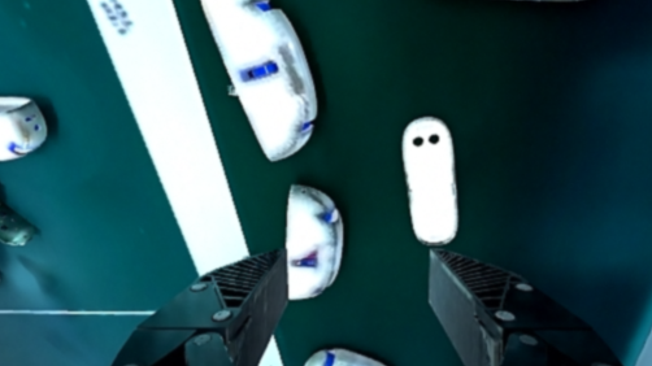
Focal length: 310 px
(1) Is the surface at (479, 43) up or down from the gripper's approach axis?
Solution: Move the gripper up.
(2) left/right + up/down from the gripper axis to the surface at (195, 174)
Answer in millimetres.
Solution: Move 119 millimetres to the left and 45 millimetres up.
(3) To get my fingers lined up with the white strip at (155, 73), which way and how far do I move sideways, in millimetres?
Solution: Just about 129 millimetres to the left.
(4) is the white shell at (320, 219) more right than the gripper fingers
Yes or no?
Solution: No
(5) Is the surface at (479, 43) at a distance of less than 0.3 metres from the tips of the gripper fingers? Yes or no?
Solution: Yes
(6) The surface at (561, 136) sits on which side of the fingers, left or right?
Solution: Going by the photo, right.
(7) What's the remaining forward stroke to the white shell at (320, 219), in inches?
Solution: 1.9 inches in the pointing direction.
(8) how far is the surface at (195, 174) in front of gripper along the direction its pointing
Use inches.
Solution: 2.9 inches along the approach axis.
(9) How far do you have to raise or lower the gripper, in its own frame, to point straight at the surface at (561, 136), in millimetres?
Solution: Go 70 millimetres up.
